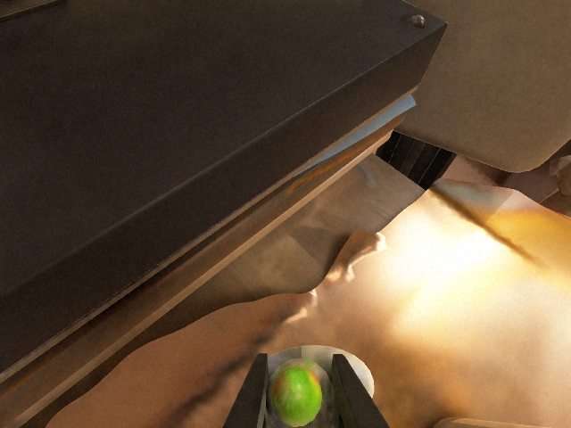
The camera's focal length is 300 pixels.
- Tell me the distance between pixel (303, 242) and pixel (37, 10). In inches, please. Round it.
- 7in
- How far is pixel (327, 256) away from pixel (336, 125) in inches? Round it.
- 4in
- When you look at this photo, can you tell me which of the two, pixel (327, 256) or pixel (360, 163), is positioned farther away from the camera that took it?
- Pixel (360, 163)
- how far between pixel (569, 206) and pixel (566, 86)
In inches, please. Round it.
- 51in
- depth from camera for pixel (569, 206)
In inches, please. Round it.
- 43in
